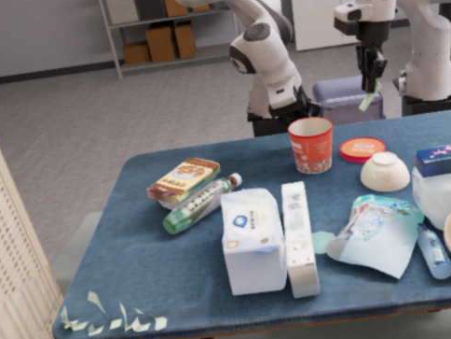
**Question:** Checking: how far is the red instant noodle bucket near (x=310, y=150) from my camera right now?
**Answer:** Approx. 117.0 cm.

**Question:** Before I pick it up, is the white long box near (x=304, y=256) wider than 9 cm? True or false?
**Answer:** False.

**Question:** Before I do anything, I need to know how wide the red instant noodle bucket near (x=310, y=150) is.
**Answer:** Approx. 9.7 cm.

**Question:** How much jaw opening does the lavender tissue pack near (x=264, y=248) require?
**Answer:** Approx. 10.9 cm.

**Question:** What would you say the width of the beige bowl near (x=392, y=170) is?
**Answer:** Approx. 10.4 cm.

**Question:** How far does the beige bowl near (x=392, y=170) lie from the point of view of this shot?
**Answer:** Approx. 108.9 cm.

